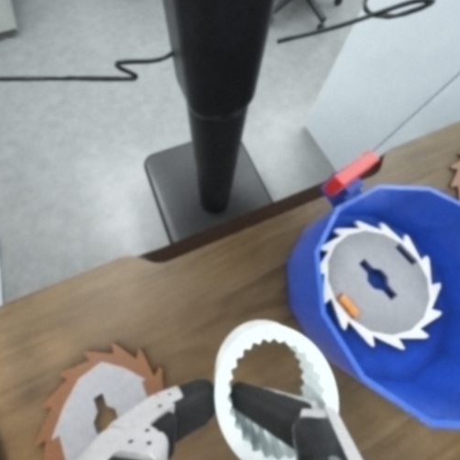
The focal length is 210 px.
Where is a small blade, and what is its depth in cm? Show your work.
Pixel: (416, 283)
Opposite edges: (378, 223), (382, 340)
Apparent size = √((382 − 378)² + (340 − 223)²) = 117 px
Physical size ≈ 12.4 cm
Depth = focal length × physical size ÷ apparent size = 210 × 12.4 ÷ 117 = 22.3 cm
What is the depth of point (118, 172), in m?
1.163
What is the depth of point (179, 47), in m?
0.283
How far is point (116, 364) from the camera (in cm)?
22.2
